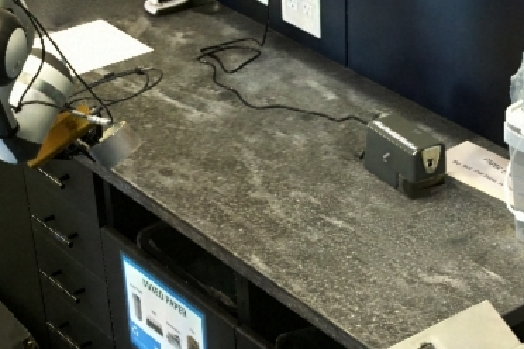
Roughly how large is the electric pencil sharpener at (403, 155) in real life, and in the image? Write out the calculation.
Physical span ~ 18.0 cm
Edges: (366, 132), (445, 182)
Span in the image = sqrt((445 - 366)**2 + (182 - 132)**2) = 93 px
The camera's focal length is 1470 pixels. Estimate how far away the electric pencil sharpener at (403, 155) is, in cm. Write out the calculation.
Distance = focal length * physical span / span in the image = 1470 * 18.0 / 93 = 284.5 cm
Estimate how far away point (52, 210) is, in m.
3.10
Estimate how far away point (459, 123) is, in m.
2.96
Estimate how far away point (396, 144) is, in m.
2.69
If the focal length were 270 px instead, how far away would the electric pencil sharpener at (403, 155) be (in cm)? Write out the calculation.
Distance = focal length * physical span / span in the image = 270 * 18.0 / 93 = 52.3 cm
